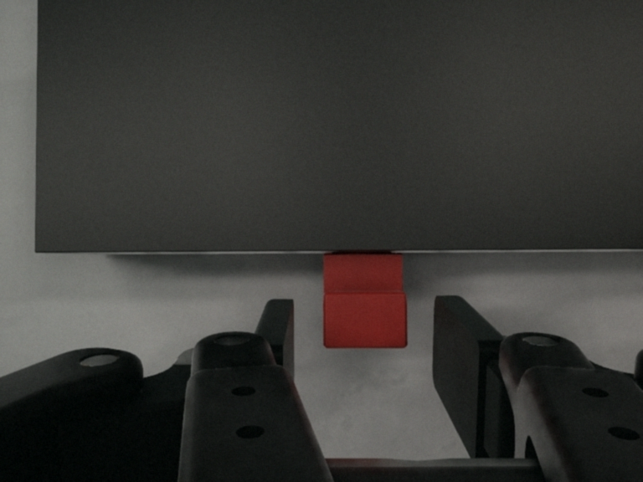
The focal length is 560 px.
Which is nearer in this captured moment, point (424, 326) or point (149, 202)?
point (149, 202)

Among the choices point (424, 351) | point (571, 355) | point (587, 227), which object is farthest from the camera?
point (424, 351)

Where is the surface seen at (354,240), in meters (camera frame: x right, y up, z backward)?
(0.007, 0.000, -0.124)

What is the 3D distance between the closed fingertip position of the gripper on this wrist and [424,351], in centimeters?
3.4

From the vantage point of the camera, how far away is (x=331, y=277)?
12.8 centimetres

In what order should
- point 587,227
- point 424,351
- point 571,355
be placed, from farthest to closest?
1. point 424,351
2. point 587,227
3. point 571,355

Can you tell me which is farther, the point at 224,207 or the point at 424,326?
the point at 424,326

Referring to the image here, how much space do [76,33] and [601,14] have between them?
0.117 m

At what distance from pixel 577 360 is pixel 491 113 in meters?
0.064

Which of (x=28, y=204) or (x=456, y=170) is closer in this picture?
(x=456, y=170)

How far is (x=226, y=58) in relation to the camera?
12.6 centimetres

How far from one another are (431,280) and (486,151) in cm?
4.8

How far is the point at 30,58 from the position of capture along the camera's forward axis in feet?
0.540

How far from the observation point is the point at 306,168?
0.125 meters

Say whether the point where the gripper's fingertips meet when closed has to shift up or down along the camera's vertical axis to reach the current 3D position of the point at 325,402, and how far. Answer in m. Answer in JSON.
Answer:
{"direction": "down", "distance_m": 0.023}

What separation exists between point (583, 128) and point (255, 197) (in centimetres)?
7.4

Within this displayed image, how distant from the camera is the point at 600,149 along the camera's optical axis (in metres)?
0.124

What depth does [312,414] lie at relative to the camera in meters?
0.160

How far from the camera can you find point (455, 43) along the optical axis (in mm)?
125

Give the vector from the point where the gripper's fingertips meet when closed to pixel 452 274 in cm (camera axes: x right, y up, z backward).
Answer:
(2.7, 1.3, -2.7)

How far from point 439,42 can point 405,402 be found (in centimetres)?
9.6

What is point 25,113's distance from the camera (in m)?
0.164

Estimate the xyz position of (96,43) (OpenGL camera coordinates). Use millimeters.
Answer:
(-50, 44, -126)

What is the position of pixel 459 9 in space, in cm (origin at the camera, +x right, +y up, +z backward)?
(3.1, 5.1, -12.5)

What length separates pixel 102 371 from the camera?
0.076 metres

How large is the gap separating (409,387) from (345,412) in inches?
0.77

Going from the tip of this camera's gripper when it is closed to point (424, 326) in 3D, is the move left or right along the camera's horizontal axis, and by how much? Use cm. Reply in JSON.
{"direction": "right", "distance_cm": 1.9}
